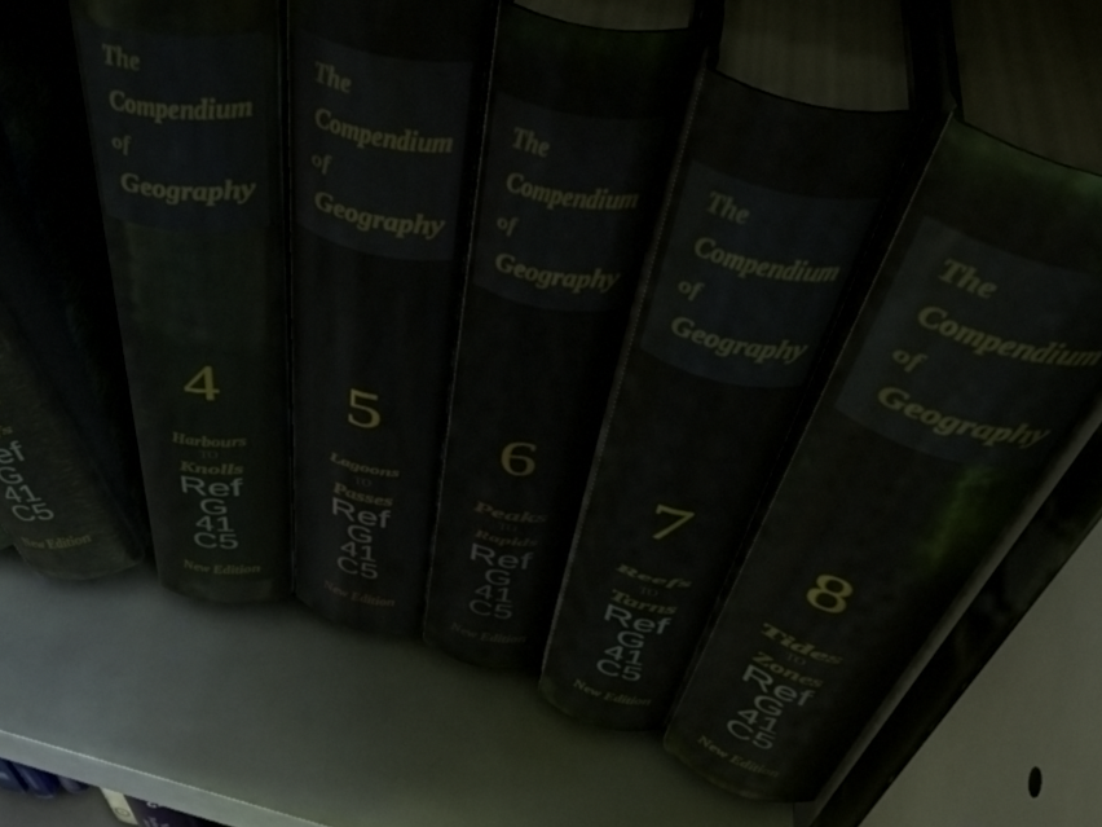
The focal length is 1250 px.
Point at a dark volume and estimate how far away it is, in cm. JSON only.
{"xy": [519, 463], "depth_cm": 38.4}
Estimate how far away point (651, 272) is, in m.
0.315
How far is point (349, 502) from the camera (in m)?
0.424
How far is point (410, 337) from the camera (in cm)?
36.5
